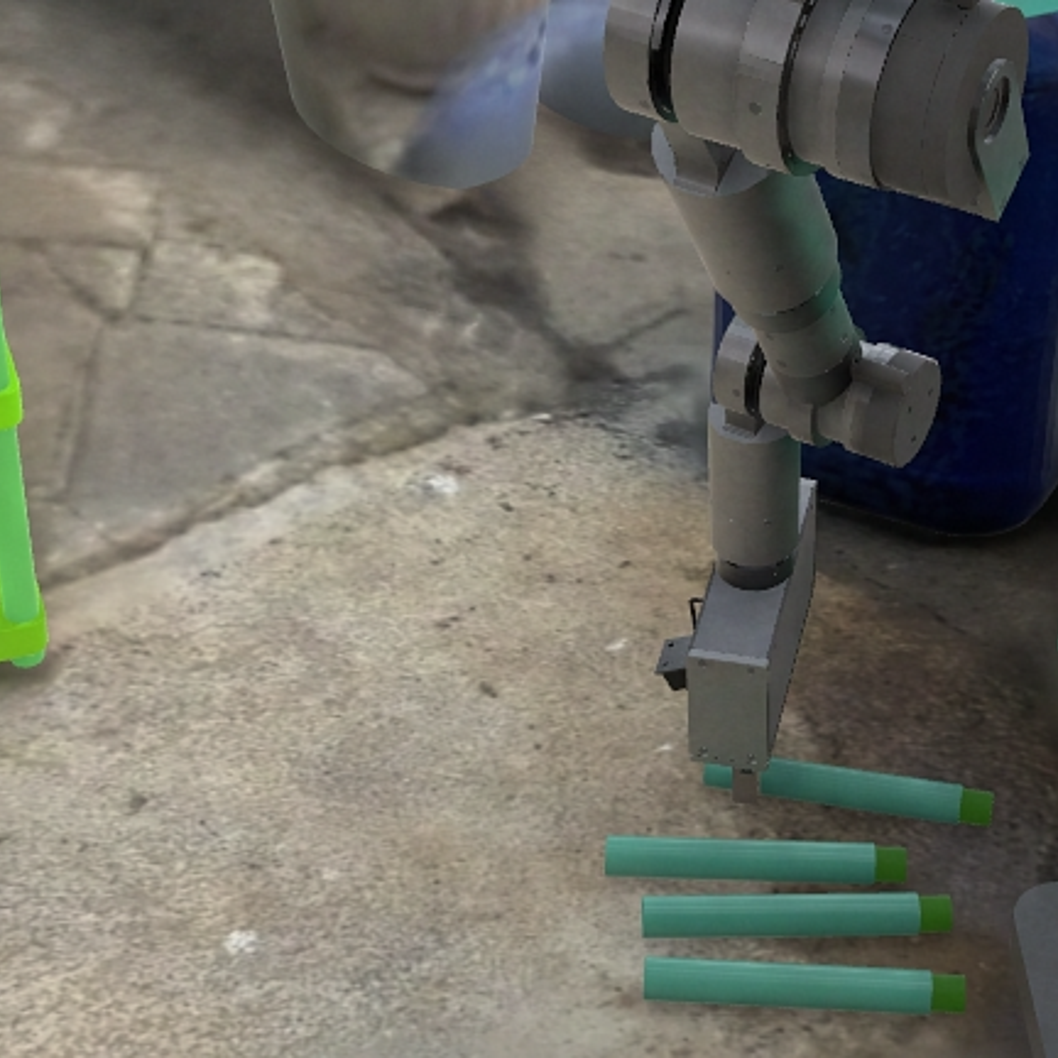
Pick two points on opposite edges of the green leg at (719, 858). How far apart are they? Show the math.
Actual size ≈ 16.9 cm
Opposite edges: (605, 855), (905, 865)
Size in the image = √((905 − 605)² + (865 − 855)²) = 300 px
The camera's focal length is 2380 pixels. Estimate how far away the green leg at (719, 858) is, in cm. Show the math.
Distance = focal length × actual size ÷ size in the image = 2380 × 16.9 ÷ 300 = 134.1 cm
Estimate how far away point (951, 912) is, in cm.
130.6
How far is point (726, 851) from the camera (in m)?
1.340
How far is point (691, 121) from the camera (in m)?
0.886
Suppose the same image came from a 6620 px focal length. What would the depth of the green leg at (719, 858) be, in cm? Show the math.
Distance = focal length × actual size ÷ size in the image = 6620 × 16.9 ÷ 300 = 372.9 cm
